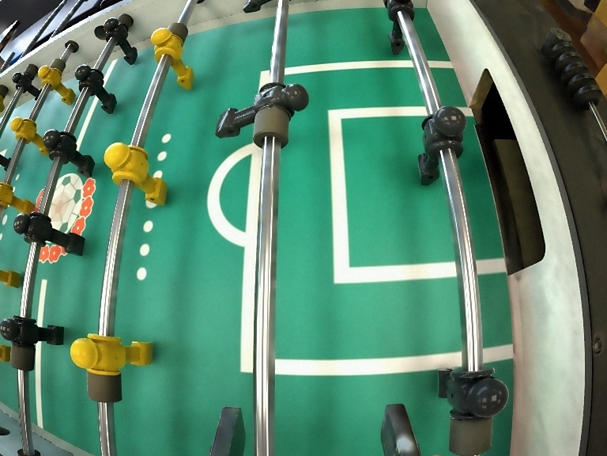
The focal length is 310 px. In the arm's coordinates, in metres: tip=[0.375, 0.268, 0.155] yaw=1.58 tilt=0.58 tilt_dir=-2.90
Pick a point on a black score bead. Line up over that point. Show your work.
Black score bead: at (589, 95)
Spot straight below the gripper: (334, 371)
Offset right in the picture ≈ 0.233 m
Offset up in the picture ≈ 0.194 m
Picture right, in the arm's axes = (cos(yaw), sin(yaw)) = (cos(1.58), sin(1.58)) = (-0.009, 1.000)
Picture up, in the arm's axes = (-sin(yaw), cos(yaw)) = (-1.000, -0.009)
Move = offset right * picture right + offset up * picture up = 0.233 * (-0.009, 1.000) + 0.194 * (-1.000, -0.009) = (-0.196, 0.231) m
Goal = tip + move = (0.375, 0.268) + (-0.196, 0.231) = (0.179, 0.499) m
Length of the move = sqrt((-0.196)^2 + 0.231^2) = 0.303 m
Lined up already (within 0.02 m)? 0.303 >= 0.02, so no
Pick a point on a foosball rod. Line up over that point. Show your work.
Foosball rod: at (126, 157)
Spot straight below the gripper: (334, 371)
Offset right in the picture ≈ -0.181 m
Offset up in the picture ≈ 0.185 m
Picture right, in the arm's axes = (cos(yaw), sin(yaw)) = (cos(1.58), sin(1.58)) = (-0.009, 1.000)
Picture up, in the arm's axes = (-sin(yaw), cos(yaw)) = (-1.000, -0.009)
Move = offset right * picture right + offset up * picture up = -0.181 * (-0.009, 1.000) + 0.185 * (-1.000, -0.009) = (-0.183, -0.183) m
Goal = tip + move = (0.375, 0.268) + (-0.183, -0.183) = (0.192, 0.085) m
Length of the move = sqrt((-0.183)^2 + (-0.183)^2) = 0.259 m
Lined up already (within 0.02 m)? 0.259 >= 0.02, so no
